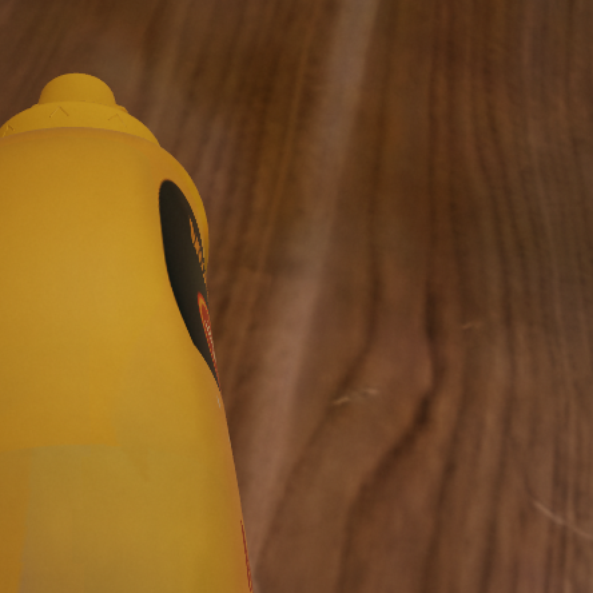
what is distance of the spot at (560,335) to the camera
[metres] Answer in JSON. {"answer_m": 0.332}
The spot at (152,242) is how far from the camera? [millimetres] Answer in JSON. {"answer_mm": 192}
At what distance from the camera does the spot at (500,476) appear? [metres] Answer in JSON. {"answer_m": 0.292}
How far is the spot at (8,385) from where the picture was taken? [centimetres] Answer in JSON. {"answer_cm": 17.2}
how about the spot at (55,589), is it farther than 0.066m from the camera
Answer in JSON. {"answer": true}
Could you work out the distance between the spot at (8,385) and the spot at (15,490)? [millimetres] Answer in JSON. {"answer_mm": 21}
